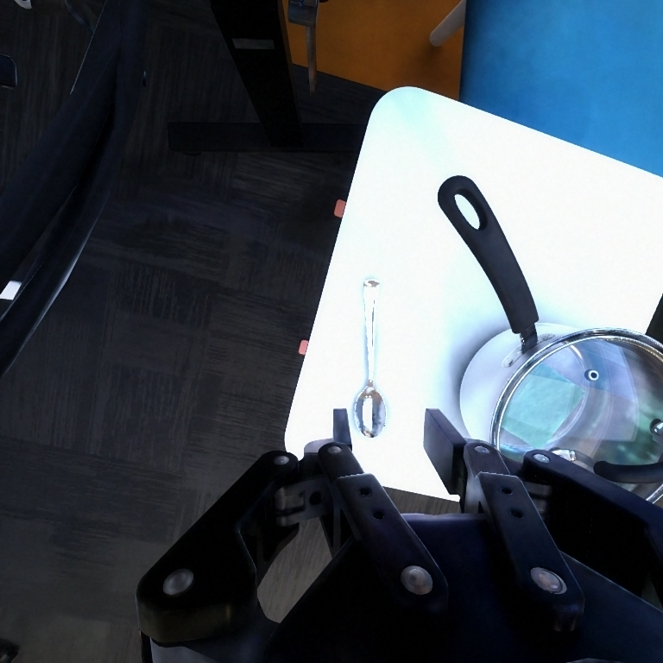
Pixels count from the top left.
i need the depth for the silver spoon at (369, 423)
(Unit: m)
Approx. 0.371 m
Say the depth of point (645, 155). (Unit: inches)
Approx. 19.7 in
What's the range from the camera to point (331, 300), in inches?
Approx. 14.1 in
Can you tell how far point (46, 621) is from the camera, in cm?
Approx. 112.8 cm
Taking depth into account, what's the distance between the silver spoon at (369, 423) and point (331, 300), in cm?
Approx. 14.3 cm
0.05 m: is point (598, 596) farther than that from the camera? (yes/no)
Yes
